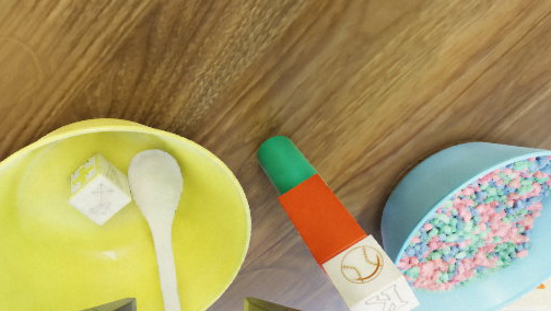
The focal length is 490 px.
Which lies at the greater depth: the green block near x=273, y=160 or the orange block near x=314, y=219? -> green block
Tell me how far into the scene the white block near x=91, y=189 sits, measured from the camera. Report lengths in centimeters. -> 29
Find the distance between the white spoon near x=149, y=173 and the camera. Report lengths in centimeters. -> 33
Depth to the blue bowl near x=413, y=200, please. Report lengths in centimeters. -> 38
